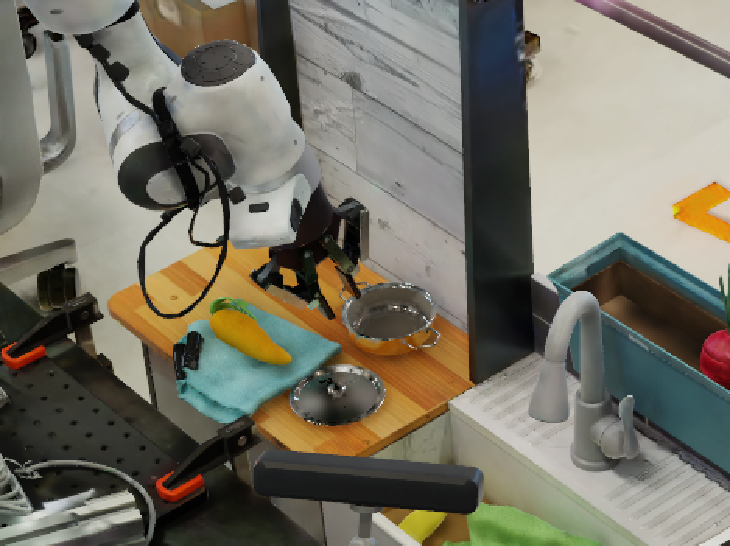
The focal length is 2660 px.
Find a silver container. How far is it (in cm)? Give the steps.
Location: (385, 305)
Opposite edges: (342, 318), (434, 318)
Size in pixels = 434 - 342 = 92 px
Real size ≈ 9.8 cm
Distance from the camera = focal length × real size / size in pixels = 2660 × 9.8 / 92 = 283.3 cm
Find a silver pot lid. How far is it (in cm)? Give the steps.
Location: (361, 399)
Opposite edges: (289, 395), (385, 395)
Size in pixels = 385 - 289 = 96 px
Real size ≈ 9.9 cm
Distance from the camera = focal length × real size / size in pixels = 2660 × 9.9 / 96 = 274.3 cm
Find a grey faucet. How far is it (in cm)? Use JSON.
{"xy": [547, 409], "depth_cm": 243.4}
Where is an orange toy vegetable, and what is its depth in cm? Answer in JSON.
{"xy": [238, 322], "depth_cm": 277.1}
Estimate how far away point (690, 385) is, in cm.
245.0
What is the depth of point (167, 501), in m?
2.390
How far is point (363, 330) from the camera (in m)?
2.796
